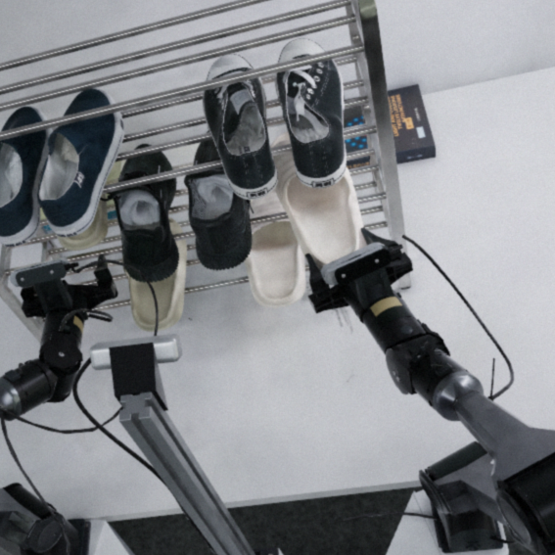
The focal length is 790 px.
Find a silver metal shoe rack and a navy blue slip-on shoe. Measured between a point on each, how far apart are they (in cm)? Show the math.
Silver metal shoe rack: at (364, 49), depth: about 96.3 cm
Navy blue slip-on shoe: at (65, 185), depth: about 117.1 cm
Offset in the image plane: about 42.0 cm
Depth offset = 117.1 - 96.3 = 20.8 cm
Distance = sqrt(offset in the image plane^2 + depth offset^2) = sqrt(42.0^2 + 20.8^2) = 46.9 cm
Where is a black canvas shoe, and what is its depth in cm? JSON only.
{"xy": [256, 176], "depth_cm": 104.5}
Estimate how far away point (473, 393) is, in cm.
84.5
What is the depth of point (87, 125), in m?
1.174
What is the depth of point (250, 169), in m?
1.036
